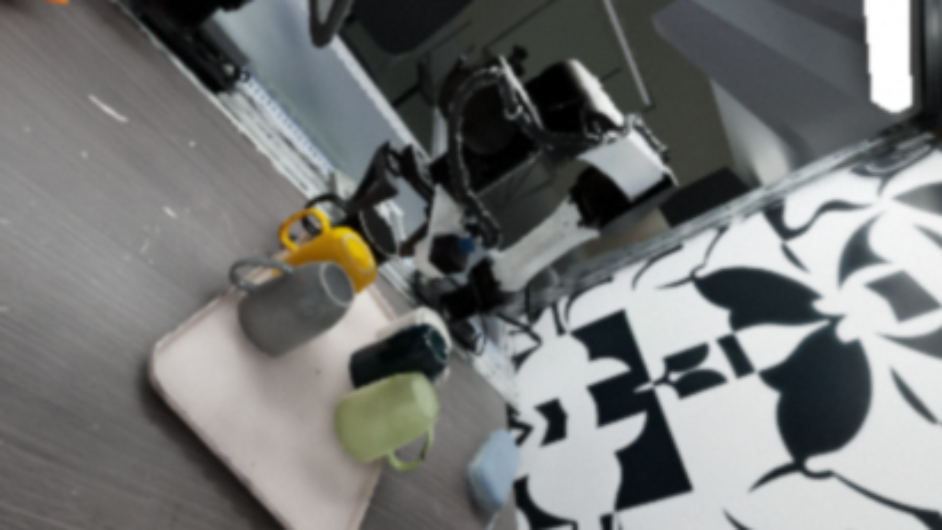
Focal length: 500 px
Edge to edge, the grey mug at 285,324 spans 11.9 centimetres.
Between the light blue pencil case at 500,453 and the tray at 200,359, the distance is 53.2 centimetres.
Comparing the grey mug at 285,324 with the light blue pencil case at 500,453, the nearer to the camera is the grey mug.
